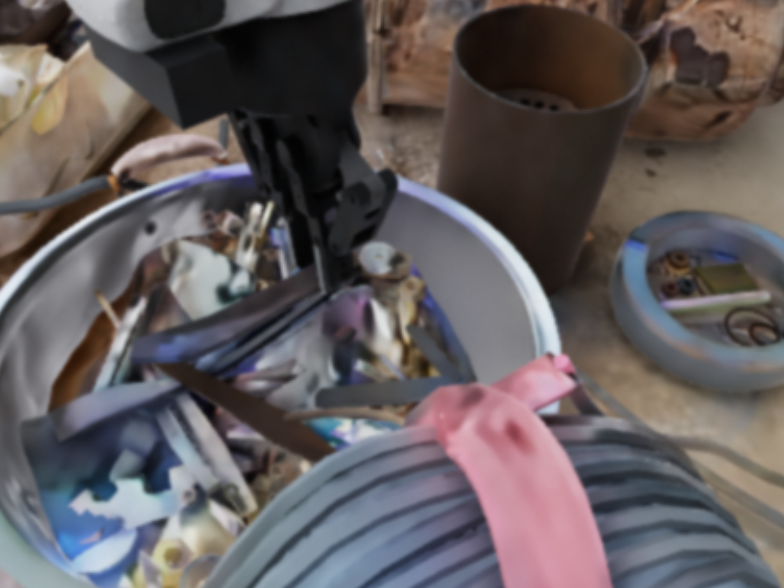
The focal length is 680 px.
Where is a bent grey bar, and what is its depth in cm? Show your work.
Location: (225, 333)
Edges: (133, 363), (318, 285)
Size in the image = √((318 - 133)² + (363 - 285)²) = 201 px
Actual size ≈ 11.5 cm
Distance = focal length × actual size / size in the image = 680 × 11.5 / 201 = 38.9 cm
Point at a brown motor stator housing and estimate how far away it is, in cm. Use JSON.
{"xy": [535, 122], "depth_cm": 42.1}
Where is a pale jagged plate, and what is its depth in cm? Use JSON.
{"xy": [141, 500], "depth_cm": 38.3}
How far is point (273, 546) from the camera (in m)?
0.228
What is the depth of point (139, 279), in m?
0.464
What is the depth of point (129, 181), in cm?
48.6
